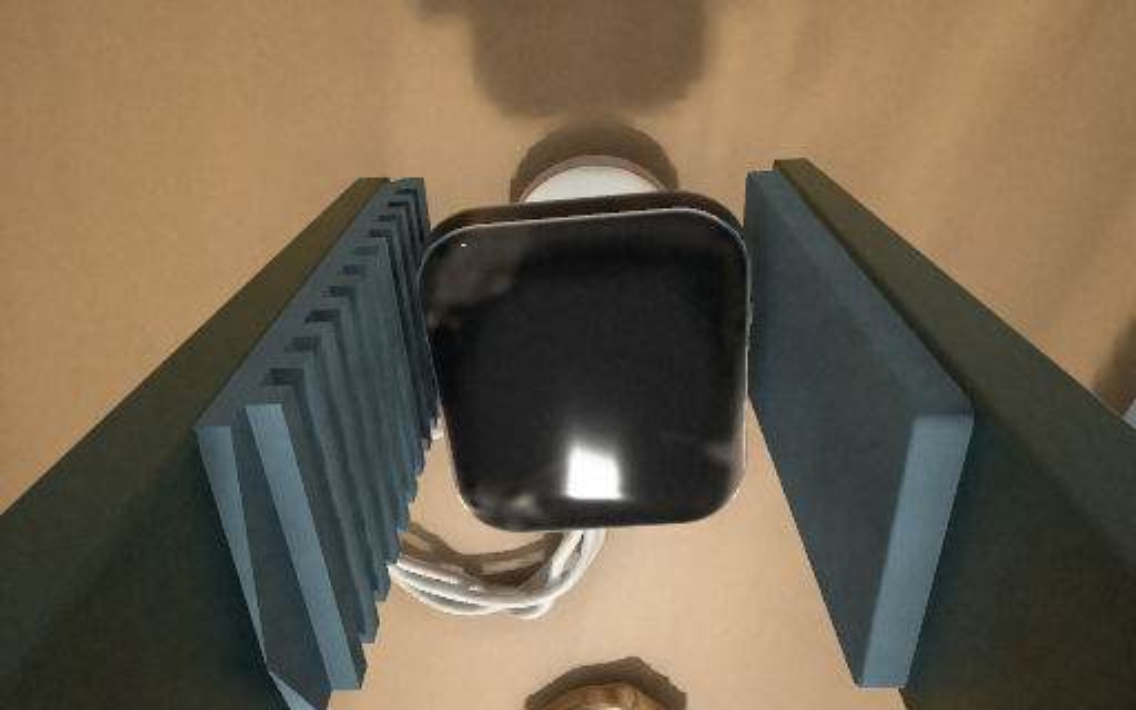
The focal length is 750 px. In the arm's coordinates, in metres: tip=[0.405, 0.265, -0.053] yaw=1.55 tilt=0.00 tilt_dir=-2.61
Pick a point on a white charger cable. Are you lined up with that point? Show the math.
White charger cable: at (433, 584)
Where the gripper would land: (582, 185)
Offset right in the picture ~ -0.034 m
Offset up in the picture ~ -0.086 m
Picture right, in the arm's axes = (cos(yaw), sin(yaw)) = (cos(1.55), sin(1.55)) = (0.021, 1.000)
Picture up, in the arm's axes = (-sin(yaw), cos(yaw)) = (-1.000, 0.021)
Move = offset right * picture right + offset up * picture up = -0.034 * (0.021, 1.000) + (-0.086) * (-1.000, 0.021) = (0.085, -0.036) m
Target = tip + move = (0.405, 0.265) + (0.085, -0.036) = (0.490, 0.229) m
Length of the move = sqrt(0.085**2 + (-0.036)**2) = 0.092 m
Lined up (within 0.02 m)? 0.092 >= 0.02, so no
